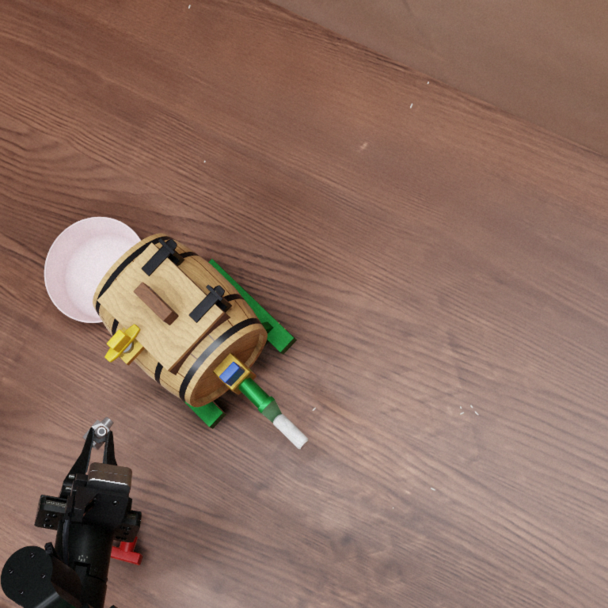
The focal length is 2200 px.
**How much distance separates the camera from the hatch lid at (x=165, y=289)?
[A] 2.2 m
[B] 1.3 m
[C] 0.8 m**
A

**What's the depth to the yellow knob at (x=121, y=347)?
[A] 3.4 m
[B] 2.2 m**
B

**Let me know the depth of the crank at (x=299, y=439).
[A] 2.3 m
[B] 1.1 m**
A

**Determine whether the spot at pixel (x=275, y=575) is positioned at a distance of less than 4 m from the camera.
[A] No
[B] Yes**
B

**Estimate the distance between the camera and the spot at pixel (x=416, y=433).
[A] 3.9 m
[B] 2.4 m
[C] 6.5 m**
B

